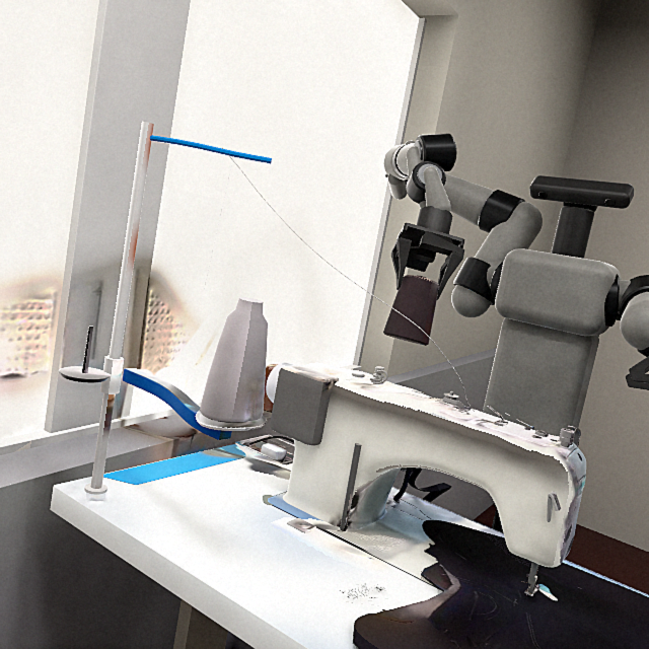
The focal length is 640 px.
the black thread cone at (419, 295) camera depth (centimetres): 100.6
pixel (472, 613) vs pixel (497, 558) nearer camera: pixel (472, 613)
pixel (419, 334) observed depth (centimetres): 100.2
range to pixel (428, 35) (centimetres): 196.4
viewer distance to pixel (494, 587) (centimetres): 88.4
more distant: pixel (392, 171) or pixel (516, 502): pixel (392, 171)
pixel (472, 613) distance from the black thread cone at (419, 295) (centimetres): 45.4
